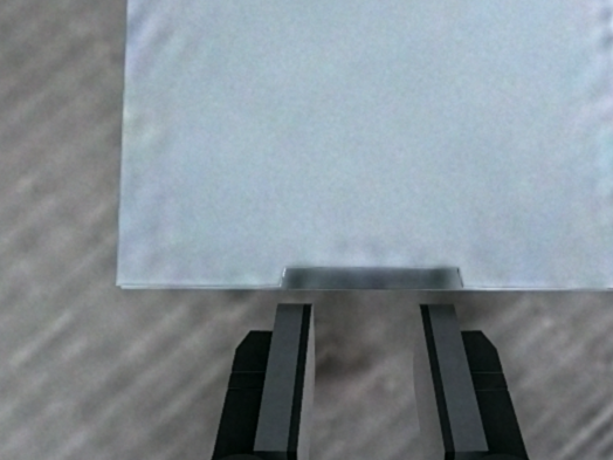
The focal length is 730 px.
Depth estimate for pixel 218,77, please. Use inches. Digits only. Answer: 5.3
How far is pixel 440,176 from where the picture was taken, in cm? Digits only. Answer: 13.1
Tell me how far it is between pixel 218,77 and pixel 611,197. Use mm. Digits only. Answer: 75
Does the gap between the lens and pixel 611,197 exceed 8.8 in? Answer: No
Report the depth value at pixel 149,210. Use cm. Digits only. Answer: 13.4
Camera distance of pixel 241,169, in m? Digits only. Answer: 0.133
